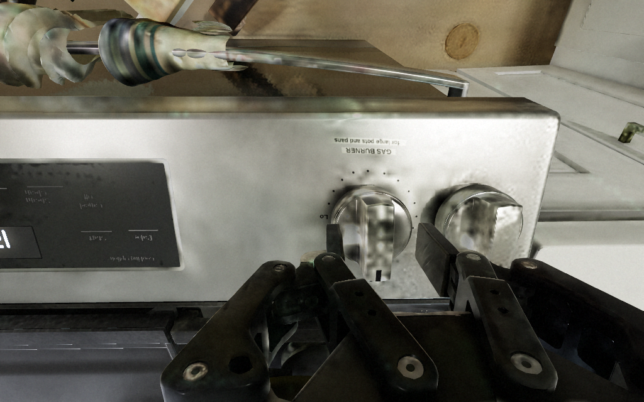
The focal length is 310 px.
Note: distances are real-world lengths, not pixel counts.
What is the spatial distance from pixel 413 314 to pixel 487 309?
2.1 centimetres

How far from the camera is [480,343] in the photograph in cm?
8.2

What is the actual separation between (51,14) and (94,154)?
0.586 feet

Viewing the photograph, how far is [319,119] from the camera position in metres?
0.19

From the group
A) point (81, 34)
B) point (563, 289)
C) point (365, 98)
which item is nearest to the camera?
point (563, 289)

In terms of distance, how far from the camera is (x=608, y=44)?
2.307 ft

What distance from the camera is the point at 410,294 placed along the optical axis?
0.23 meters

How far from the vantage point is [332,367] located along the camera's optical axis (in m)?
0.07

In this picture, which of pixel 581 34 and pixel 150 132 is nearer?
pixel 150 132

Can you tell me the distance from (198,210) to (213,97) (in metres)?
0.08

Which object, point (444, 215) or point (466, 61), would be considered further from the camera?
point (466, 61)

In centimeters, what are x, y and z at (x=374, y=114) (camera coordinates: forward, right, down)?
(18.9, 3.3, -5.4)

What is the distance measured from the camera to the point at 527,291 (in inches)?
4.42

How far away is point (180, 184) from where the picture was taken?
0.20 meters

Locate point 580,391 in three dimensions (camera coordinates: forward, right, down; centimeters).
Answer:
(6.8, 5.8, 4.3)

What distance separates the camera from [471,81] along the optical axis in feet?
2.47

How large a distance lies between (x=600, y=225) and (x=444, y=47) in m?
0.91
